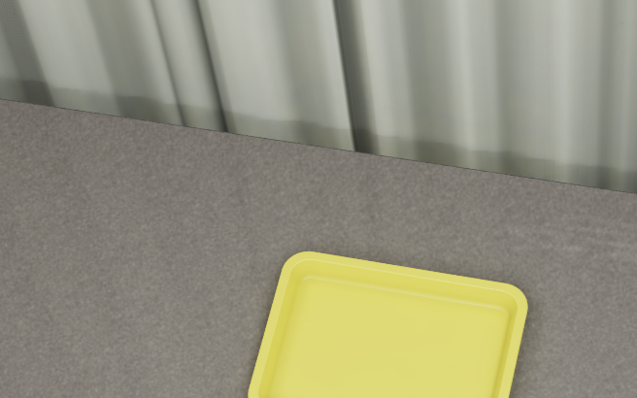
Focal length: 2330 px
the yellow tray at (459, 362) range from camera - 3.66 meters
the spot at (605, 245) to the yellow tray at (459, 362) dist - 0.31 meters
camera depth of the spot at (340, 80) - 3.84 meters
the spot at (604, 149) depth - 3.84 meters
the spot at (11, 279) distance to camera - 3.82 meters
